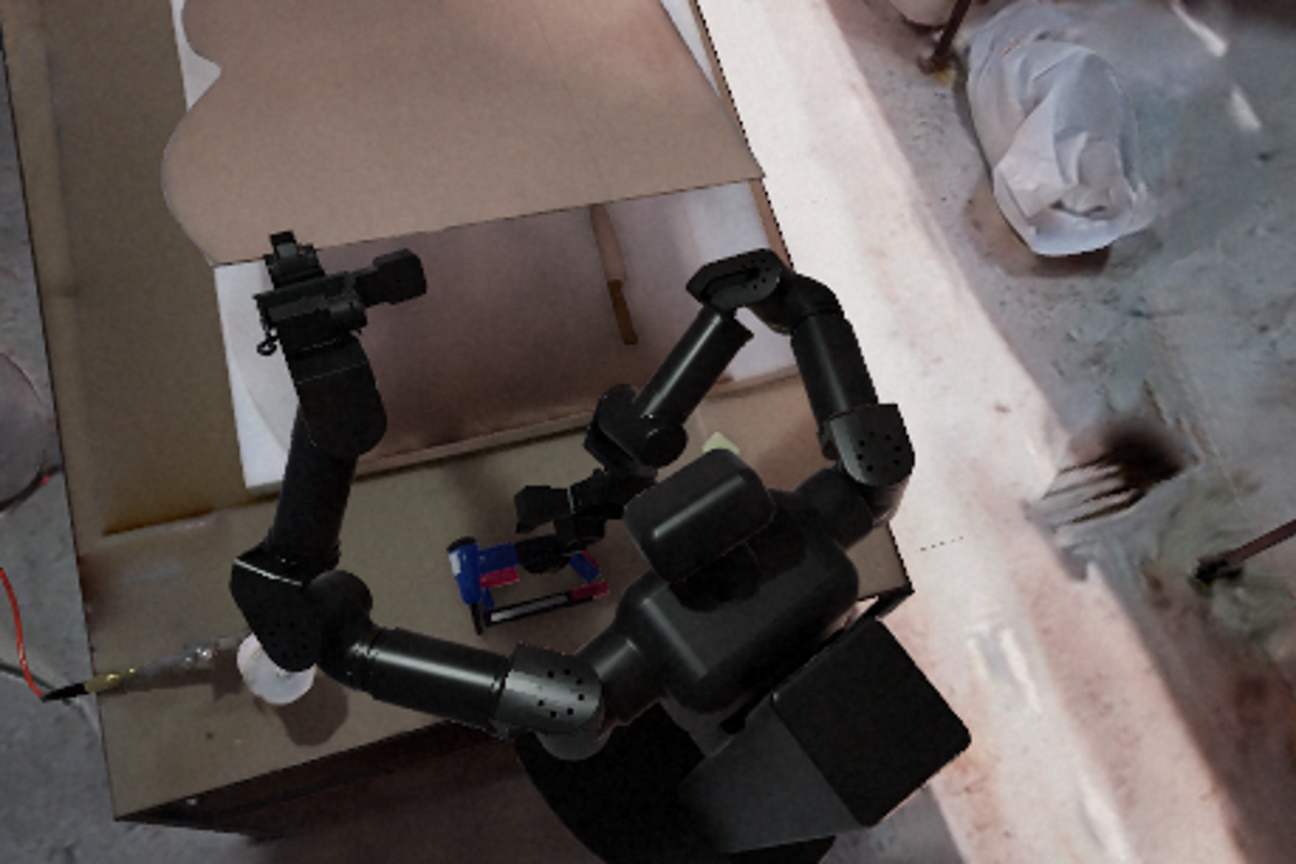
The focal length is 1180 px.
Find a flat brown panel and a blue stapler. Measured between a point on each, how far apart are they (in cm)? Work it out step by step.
Flat brown panel: at (405, 108), depth ~ 167.0 cm
Blue stapler: at (489, 563), depth ~ 180.2 cm
Difference in the image plane ~ 66.3 cm
Depth difference = 180.2 - 167.0 = 13.2 cm
Distance = sqrt(difference in the image plane**2 + depth difference**2) = sqrt(66.3**2 + 13.2**2) = 67.6 cm
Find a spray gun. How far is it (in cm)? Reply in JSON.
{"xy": [184, 656], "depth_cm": 166.9}
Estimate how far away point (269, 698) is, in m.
1.602
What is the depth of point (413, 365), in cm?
188.4
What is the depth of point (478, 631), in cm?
178.2
